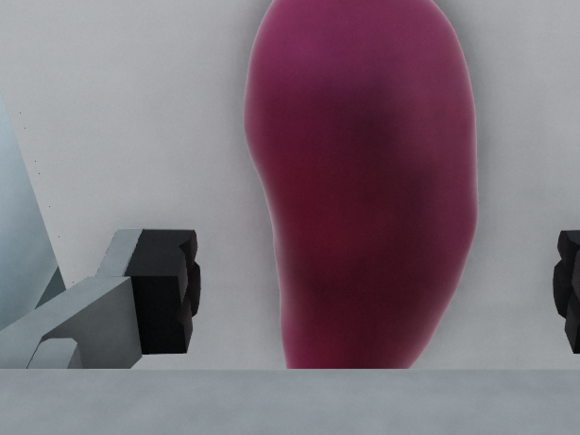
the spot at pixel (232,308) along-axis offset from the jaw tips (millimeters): 33
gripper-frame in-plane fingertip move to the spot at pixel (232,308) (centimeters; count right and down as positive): (-3.6, 4.1)
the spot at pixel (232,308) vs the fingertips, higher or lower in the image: lower
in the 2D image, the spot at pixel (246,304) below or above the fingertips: below
